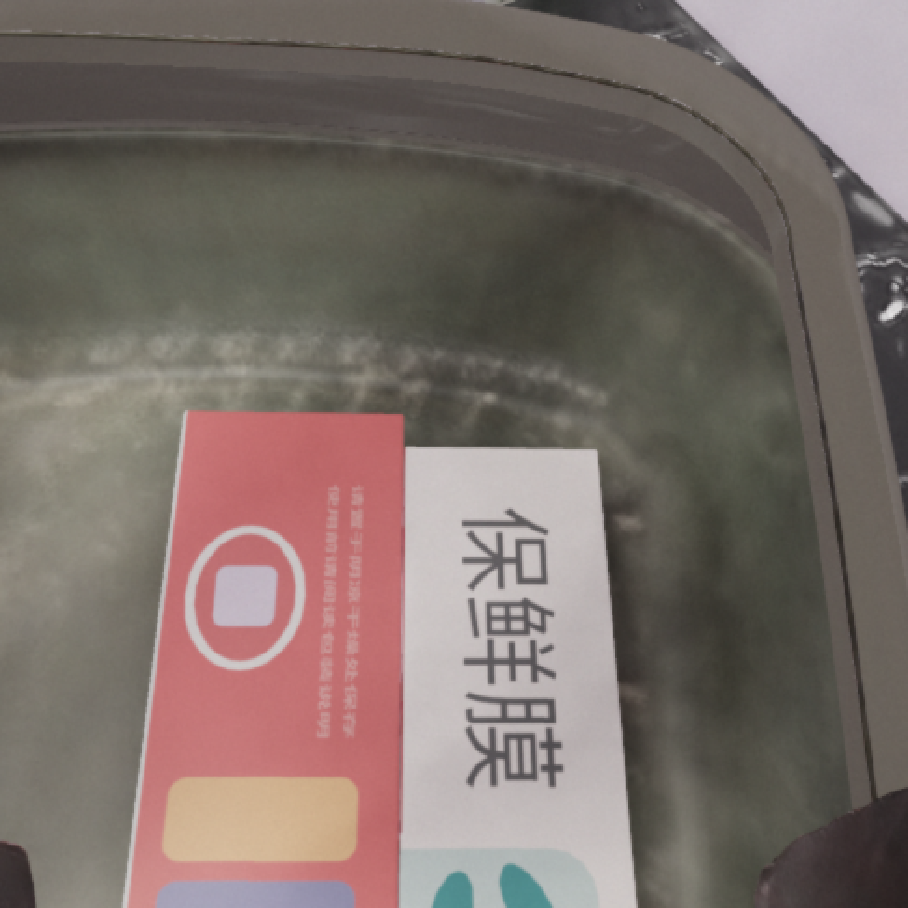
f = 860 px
State whether the spot at pixel <608, 357> appears left or right of the gripper.
[A] left
[B] right
-> B
Am I supposed to move up or down in my camera frame to point at the spot at pixel <608, 357>?
[A] up
[B] down
-> A
Operator check: the spot at pixel <679, 269> left or right of TCP?
[A] left
[B] right
-> B
The spot at pixel <481, 170> - right of the hand or not?
[A] Yes
[B] No
-> A
The spot at pixel <481, 170>: does the gripper go up or down in its camera picture to point straight at it?
[A] up
[B] down
-> A
I'd like to know the vertical offset, gripper frame, from my fingers' line to the spot at pixel <679, 269>.
[A] down by 6.9 centimeters
[B] up by 6.9 centimeters
-> B
